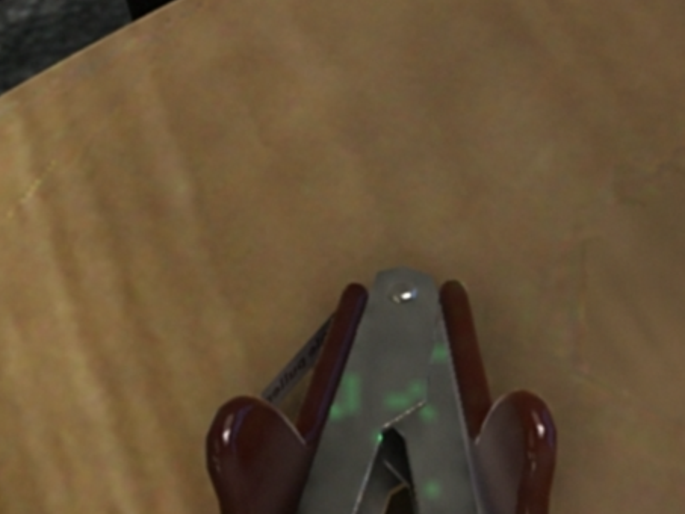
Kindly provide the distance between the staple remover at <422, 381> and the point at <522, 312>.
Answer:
About 3.1 cm
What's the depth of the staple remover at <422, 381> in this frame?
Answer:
About 20.5 cm
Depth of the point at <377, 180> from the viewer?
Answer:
About 24.7 cm
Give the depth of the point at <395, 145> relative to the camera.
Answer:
About 25.0 cm
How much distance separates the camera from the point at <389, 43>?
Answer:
About 26.2 cm
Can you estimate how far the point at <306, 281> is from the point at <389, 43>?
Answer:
About 4.4 cm
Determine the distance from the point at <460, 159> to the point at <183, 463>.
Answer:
About 5.9 cm
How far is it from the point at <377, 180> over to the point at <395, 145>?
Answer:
About 0.7 cm
